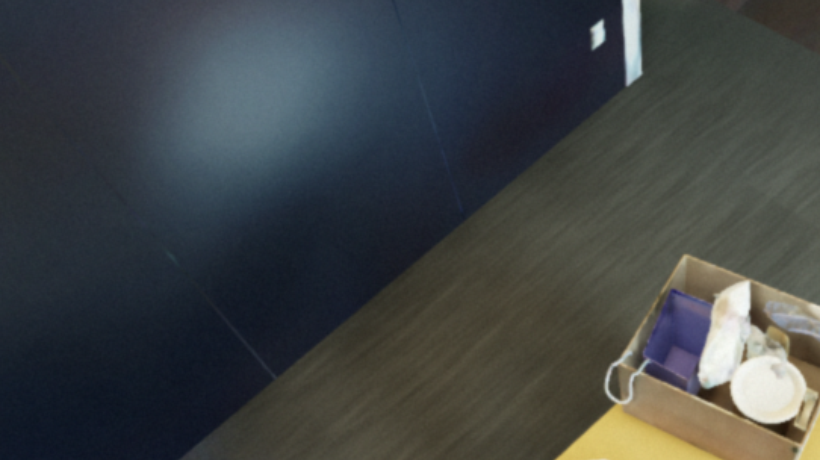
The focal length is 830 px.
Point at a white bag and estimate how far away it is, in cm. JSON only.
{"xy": [713, 366], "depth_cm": 200.4}
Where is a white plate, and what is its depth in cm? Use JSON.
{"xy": [784, 403], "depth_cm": 200.3}
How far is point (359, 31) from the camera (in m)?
2.684
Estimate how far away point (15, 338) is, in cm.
242.2
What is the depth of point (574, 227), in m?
3.580
